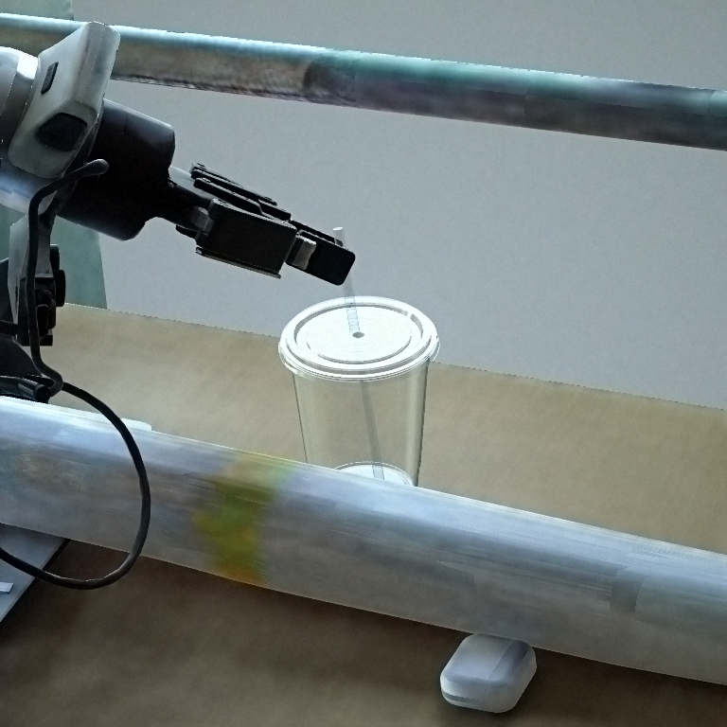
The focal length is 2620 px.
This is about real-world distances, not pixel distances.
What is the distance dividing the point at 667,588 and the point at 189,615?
0.294 m

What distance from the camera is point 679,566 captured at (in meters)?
1.470

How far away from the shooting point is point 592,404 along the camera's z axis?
174.0 cm

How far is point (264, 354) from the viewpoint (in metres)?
1.821

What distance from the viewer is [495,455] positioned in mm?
1693

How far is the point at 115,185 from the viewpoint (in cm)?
152.2

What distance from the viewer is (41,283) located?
1.491m

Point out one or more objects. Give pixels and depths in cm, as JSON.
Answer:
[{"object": "small white case", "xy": [481, 682], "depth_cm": 145.9}, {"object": "clear plastic cup lid", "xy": [414, 343], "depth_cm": 159.6}, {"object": "drinking straw", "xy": [352, 310], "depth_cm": 160.1}, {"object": "long white tube", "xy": [619, 598], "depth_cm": 146.2}]

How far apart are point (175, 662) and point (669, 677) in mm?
286

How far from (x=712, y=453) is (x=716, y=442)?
0.014 m

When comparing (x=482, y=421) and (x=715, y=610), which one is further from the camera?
(x=482, y=421)

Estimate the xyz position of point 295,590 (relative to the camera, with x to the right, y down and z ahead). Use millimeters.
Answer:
(-40, 134, 1546)

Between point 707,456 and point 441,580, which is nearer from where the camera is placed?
point 441,580

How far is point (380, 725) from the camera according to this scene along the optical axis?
4.803ft

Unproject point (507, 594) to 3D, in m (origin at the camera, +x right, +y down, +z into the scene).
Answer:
(0.082, 0.131, 1.485)

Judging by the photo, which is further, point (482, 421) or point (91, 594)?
point (482, 421)

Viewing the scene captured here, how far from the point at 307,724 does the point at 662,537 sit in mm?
272

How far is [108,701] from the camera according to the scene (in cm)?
149.6
